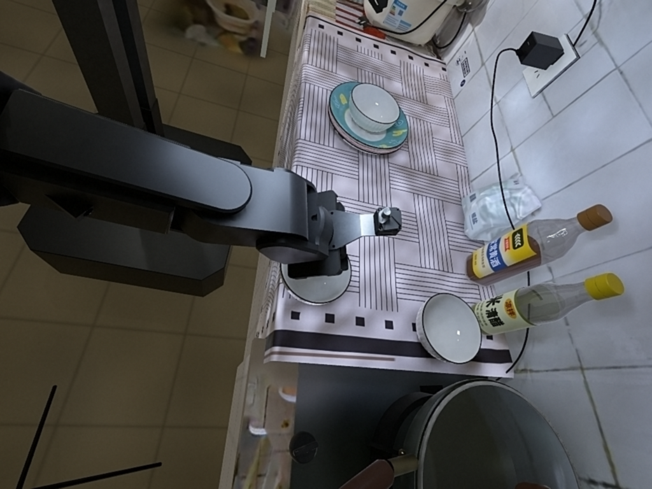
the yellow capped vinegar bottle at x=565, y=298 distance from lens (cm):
44.3
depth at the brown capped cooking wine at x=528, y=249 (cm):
51.0
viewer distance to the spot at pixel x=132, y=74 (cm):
72.7
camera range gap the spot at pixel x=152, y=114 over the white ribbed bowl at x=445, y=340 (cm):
27.8
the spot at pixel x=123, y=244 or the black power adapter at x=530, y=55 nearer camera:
black power adapter at x=530, y=55
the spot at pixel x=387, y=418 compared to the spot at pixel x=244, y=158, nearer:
spot at pixel x=387, y=418
